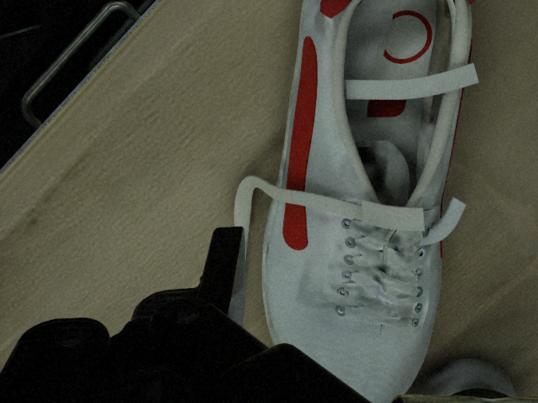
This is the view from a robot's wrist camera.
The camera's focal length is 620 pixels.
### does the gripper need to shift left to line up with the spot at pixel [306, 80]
Yes

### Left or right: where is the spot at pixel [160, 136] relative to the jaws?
Left

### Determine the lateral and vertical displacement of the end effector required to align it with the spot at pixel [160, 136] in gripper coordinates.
9.6 centimeters left and 1.2 centimeters down

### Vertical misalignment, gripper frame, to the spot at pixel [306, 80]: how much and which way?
2.4 centimeters up

